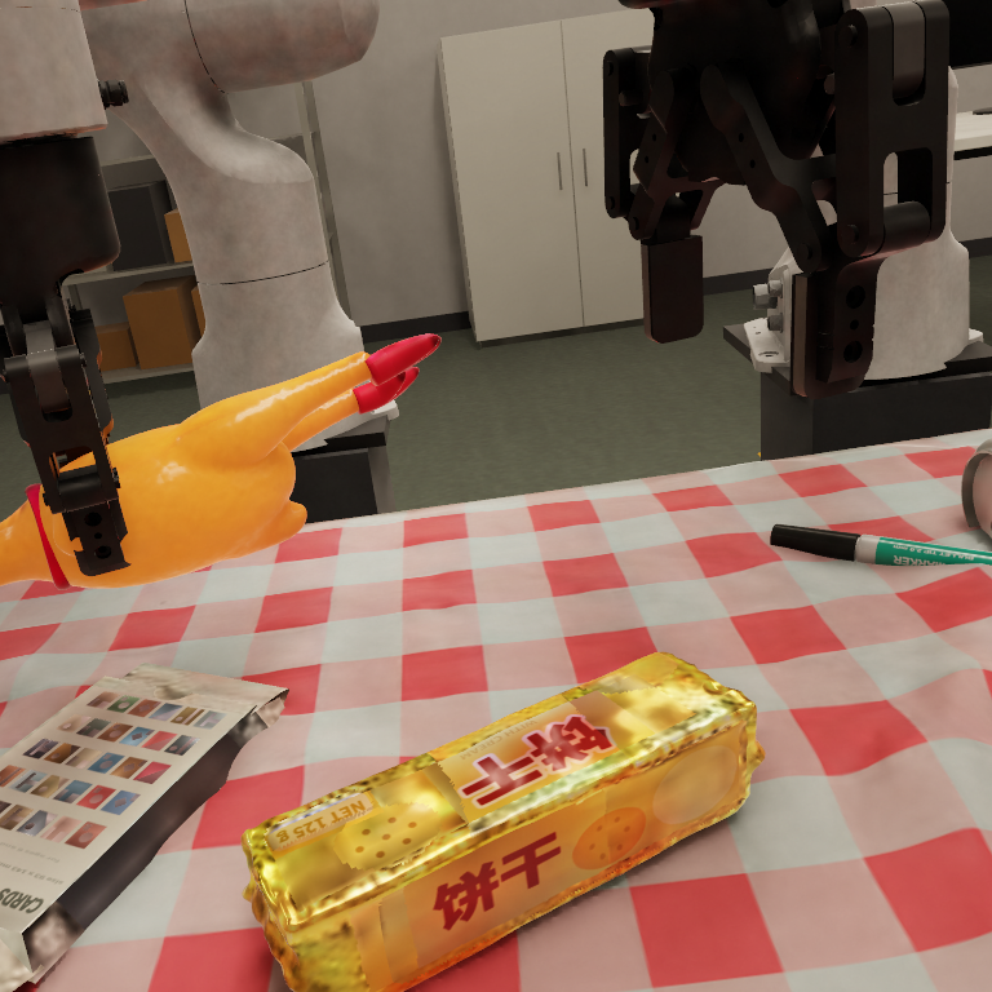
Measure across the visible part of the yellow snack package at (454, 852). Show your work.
Real size ≈ 17.6 cm
Endpoints: (264, 936), (756, 722)
Size in pixels = √((756 - 264)² + (936 - 722)²) = 537 px
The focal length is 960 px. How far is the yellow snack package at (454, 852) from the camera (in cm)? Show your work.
Distance = focal length × real size / size in pixels = 960 × 17.6 / 537 = 31.5 cm
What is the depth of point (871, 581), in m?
0.479
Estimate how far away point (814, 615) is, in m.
0.463
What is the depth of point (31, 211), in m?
0.339
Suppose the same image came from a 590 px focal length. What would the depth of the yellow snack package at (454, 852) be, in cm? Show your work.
Distance = focal length × real size / size in pixels = 590 × 17.6 / 537 = 19.3 cm
